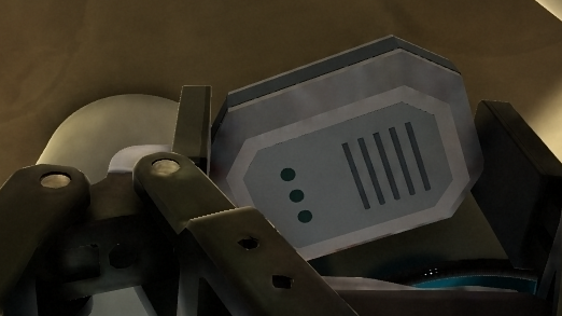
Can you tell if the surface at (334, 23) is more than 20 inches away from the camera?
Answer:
no
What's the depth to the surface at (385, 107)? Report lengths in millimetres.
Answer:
148 millimetres
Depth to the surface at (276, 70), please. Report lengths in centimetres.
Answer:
23.8 centimetres
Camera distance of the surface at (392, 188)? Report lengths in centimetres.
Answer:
15.7 centimetres
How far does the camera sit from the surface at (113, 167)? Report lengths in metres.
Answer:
0.129 metres
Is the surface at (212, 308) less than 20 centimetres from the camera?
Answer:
yes
